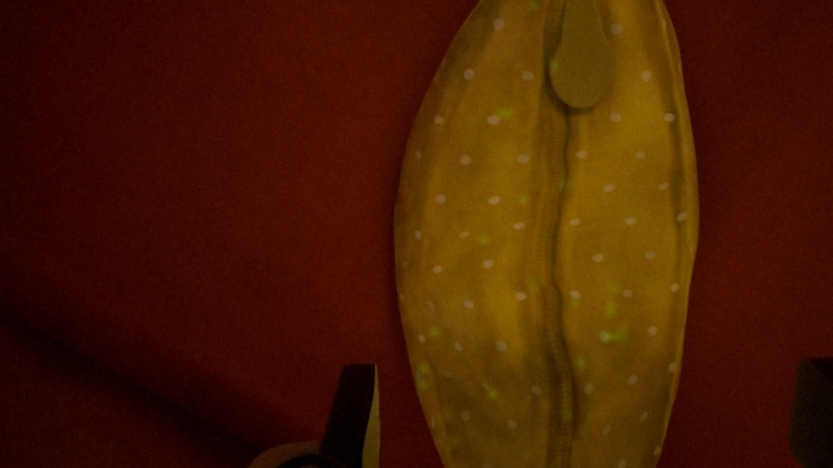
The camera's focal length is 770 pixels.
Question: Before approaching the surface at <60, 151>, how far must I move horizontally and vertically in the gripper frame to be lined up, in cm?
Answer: left: 14.7 cm; up: 3.6 cm

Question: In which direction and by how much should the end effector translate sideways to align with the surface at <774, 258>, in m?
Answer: right: 0.077 m

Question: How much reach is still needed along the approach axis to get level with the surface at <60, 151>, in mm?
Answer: around 84 mm

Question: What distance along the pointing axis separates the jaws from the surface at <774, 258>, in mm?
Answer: around 75 mm

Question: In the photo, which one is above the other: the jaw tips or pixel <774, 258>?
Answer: pixel <774, 258>

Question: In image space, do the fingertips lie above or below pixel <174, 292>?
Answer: below

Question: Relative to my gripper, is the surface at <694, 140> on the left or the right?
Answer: right

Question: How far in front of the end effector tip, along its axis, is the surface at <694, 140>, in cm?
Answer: around 7.0 cm

